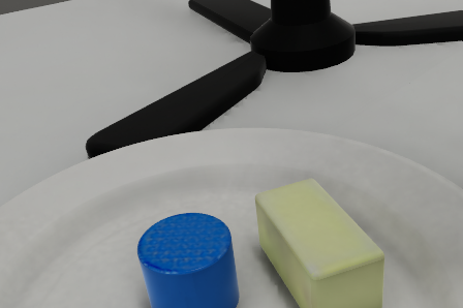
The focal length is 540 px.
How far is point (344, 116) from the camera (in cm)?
24.5
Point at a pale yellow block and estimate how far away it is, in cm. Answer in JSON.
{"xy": [292, 223], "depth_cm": 14.8}
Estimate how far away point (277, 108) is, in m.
0.262
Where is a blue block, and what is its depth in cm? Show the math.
Location: (193, 295)
Opposite edges: (143, 279), (235, 266)
Size in the image = √((235 − 143)² + (279 − 266)²) = 93 px
True size ≈ 2.5 cm
Distance from the camera = focal length × true size ÷ size in the image = 540 × 2.5 ÷ 93 = 14.5 cm
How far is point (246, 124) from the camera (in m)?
0.252
